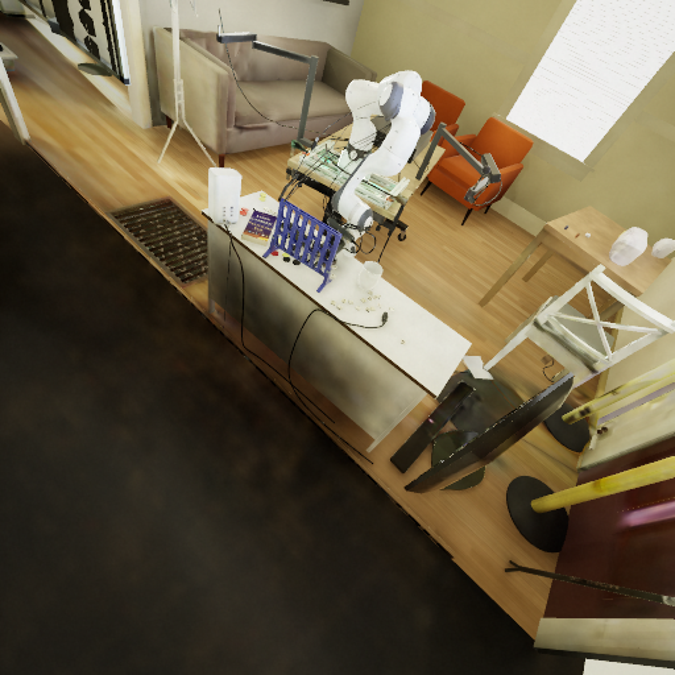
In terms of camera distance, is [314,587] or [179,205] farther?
[179,205]

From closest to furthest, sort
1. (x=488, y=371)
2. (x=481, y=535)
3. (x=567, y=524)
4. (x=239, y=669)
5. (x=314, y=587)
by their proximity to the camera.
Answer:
(x=239, y=669) → (x=314, y=587) → (x=481, y=535) → (x=567, y=524) → (x=488, y=371)

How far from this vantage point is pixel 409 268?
8.921ft

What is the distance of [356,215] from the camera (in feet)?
4.47

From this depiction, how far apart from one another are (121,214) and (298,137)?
1296 millimetres

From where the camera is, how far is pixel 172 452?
4.627 feet

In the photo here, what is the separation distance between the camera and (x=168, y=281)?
1.95m

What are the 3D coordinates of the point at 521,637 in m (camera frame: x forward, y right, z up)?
(1.361, 0.732, -1.194)

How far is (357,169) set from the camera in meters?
1.31

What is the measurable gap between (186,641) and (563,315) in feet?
6.87

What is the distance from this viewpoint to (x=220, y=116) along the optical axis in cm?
249.8

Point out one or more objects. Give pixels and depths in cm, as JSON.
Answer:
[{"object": "white mug", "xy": [371, 269], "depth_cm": 142.3}, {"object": "white router", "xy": [220, 179], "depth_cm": 126.5}, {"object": "sound bar", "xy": [452, 402], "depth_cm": 195.6}, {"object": "television", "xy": [458, 467], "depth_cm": 126.8}, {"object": "chair", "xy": [579, 352], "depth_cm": 185.8}, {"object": "dark rod", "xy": [653, 596], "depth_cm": 102.7}]

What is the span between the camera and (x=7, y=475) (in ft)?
3.98

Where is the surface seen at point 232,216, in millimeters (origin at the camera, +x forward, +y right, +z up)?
(1410, -432, 497)

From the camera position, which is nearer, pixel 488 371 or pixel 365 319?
pixel 365 319

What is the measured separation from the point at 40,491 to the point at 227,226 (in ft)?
3.91

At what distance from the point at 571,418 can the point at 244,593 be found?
1987 mm

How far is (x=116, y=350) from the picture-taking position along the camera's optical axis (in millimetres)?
1613
